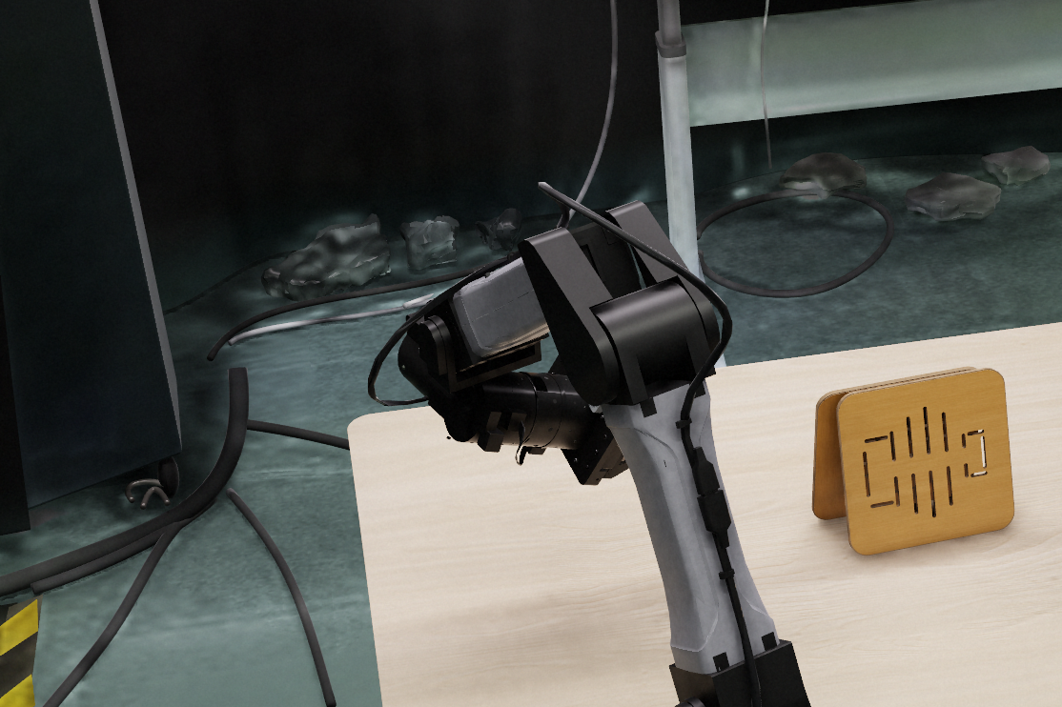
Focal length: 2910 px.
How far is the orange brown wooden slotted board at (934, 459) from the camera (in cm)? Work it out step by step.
Actual span ≈ 14.1 cm
Endpoints: (842, 477), (1009, 446)
Span in pixels = √((1009 − 842)² + (477 − 446)²) = 170 px
Depth = focal length × actual span ÷ span in pixels = 2910 × 14.1 ÷ 170 = 241.4 cm
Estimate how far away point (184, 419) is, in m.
4.024
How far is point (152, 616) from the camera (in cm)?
360.7
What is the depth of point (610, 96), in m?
4.071
